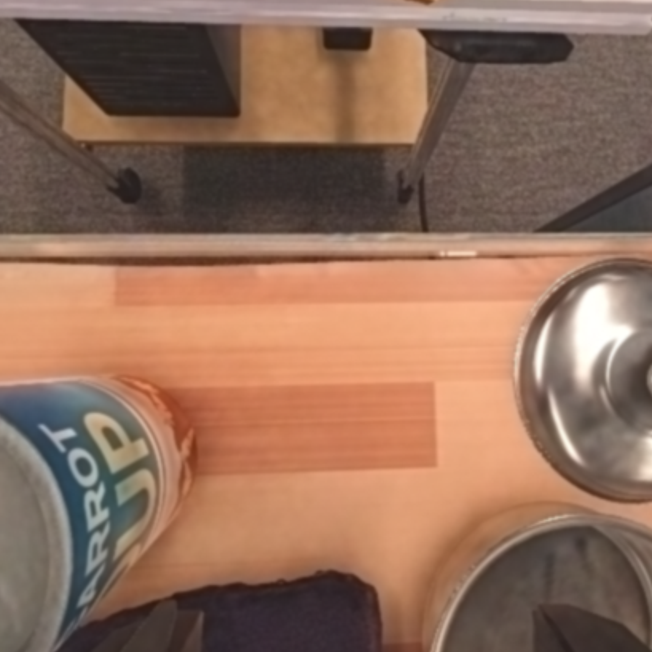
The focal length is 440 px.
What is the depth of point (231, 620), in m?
0.14
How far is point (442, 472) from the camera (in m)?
0.16
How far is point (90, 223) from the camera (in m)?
0.68
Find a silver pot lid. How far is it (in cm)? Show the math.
Position in the image: (595, 373)
Opposite edges: (631, 258), (631, 503)
Apparent span = 503 - 258 = 245 px
True span ≈ 8.9 cm
Distance = focal length × true span / apparent span = 440 × 8.9 / 245 = 16.0 cm
